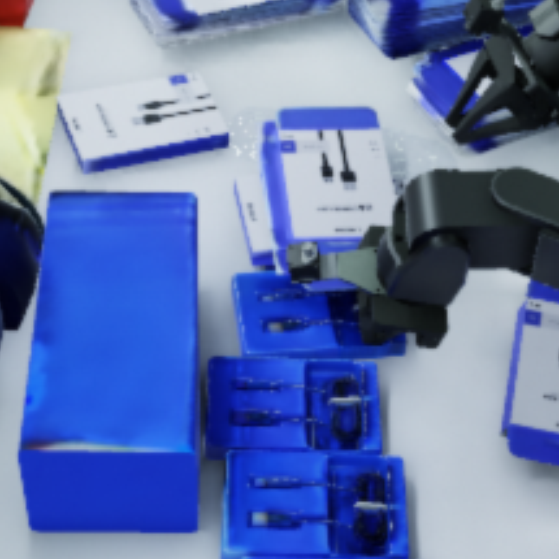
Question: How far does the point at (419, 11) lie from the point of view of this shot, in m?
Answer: 1.52 m

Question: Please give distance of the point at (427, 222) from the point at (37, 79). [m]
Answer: 0.58 m

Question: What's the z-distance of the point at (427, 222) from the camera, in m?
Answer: 1.08 m

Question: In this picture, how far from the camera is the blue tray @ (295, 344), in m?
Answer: 1.24 m

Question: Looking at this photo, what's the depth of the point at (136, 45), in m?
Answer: 1.55 m

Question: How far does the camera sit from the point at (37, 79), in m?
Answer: 1.49 m

